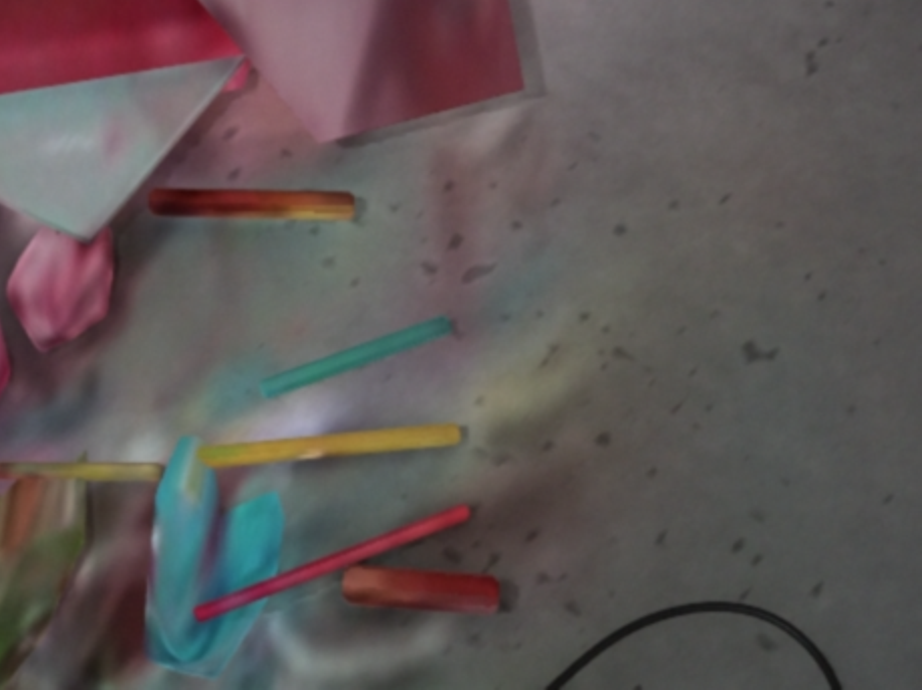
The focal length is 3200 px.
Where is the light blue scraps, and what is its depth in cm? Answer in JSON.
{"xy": [184, 548], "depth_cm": 123.0}
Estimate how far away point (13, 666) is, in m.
1.22
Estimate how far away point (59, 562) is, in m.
1.24
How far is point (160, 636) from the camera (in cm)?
121.3
